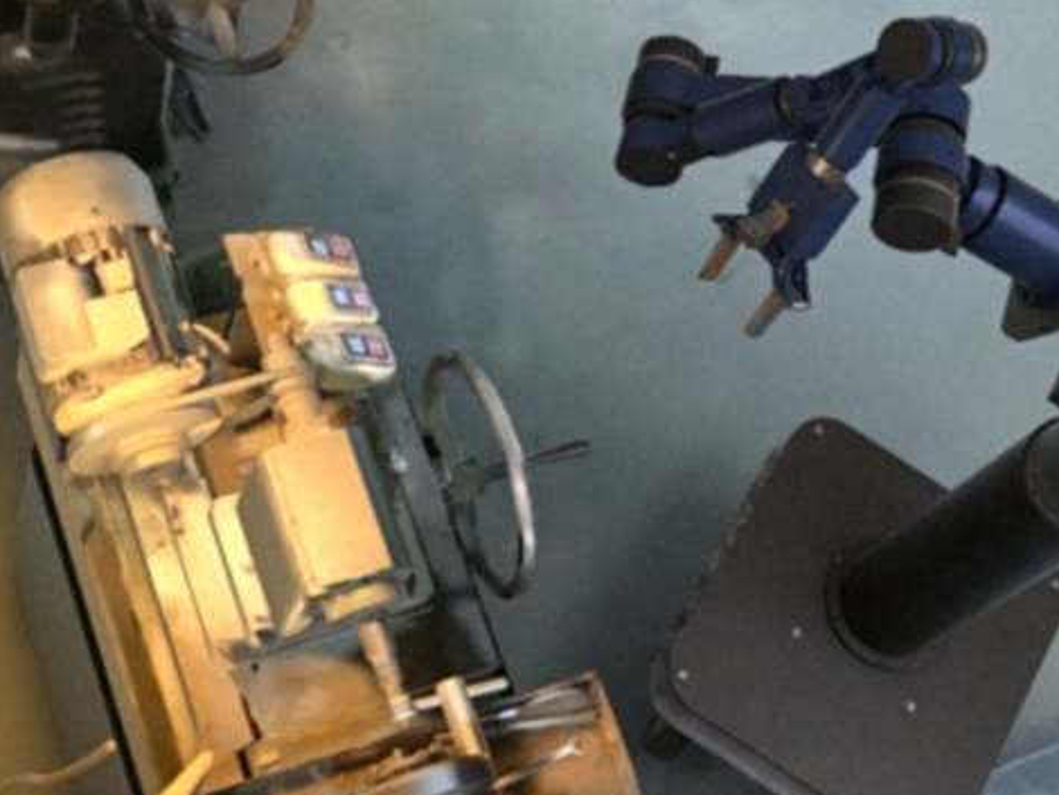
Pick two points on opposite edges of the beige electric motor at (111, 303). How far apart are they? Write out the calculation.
Physical span ≈ 35.0 cm
Endpoints: (24, 171), (203, 441)
Apparent span = sqrt((203 - 24)^2 + (441 - 171)^2) = 324 px
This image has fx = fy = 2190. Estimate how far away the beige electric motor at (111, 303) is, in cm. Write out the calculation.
Distance = focal length * physical span / apparent span = 2190 * 35.0 / 324 = 236.6 cm
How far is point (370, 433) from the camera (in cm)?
251.5
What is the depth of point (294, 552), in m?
2.242
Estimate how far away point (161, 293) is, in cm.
235.4
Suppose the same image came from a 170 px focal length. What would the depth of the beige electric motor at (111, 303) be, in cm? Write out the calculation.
Distance = focal length * physical span / apparent span = 170 * 35.0 / 324 = 18.4 cm
